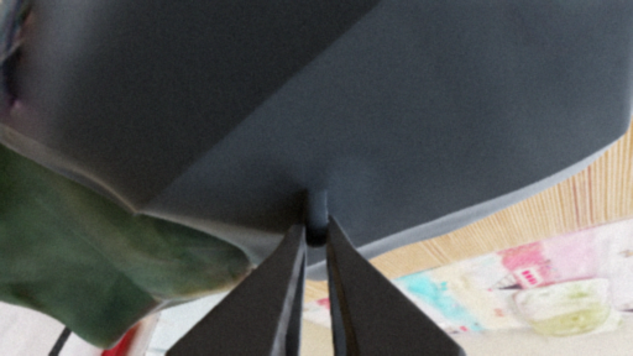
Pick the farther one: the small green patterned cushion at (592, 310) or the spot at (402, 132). small green patterned cushion at (592, 310)
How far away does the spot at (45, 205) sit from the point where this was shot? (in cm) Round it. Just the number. 18
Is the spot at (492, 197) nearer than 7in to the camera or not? yes
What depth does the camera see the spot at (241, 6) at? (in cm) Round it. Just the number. 7
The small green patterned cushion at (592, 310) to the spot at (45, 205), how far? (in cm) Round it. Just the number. 131
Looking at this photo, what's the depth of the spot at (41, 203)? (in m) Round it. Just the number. 0.18
